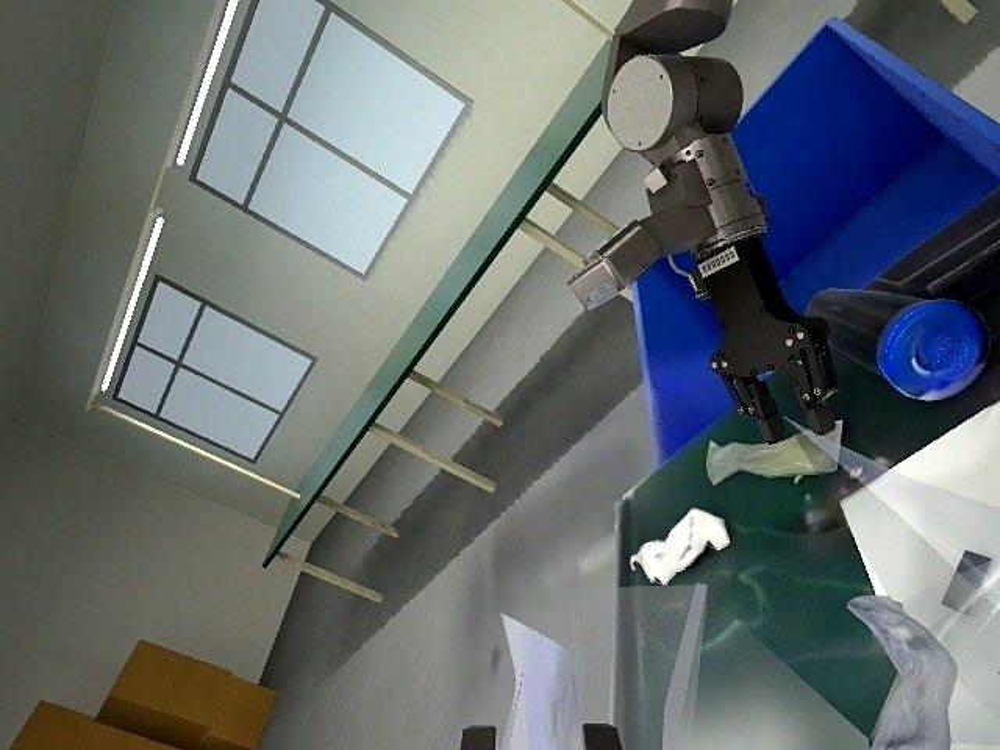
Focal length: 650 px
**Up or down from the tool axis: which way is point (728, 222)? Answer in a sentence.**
To aim directly at point (728, 222), the end effector must shift, in its own frame, up.

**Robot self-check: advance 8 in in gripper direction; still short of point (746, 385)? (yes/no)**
yes

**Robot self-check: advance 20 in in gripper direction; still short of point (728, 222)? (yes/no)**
no

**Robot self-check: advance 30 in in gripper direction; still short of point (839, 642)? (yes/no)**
no

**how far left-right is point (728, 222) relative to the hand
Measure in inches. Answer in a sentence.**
Measured sideways from the fingers, the position of point (728, 222) is 5.8 in right.

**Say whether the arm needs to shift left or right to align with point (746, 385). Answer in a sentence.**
Compared with the jaws, point (746, 385) is off to the right.

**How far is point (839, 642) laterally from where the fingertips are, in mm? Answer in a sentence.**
To line the gripper up with point (839, 642), it needs to move 240 mm right.

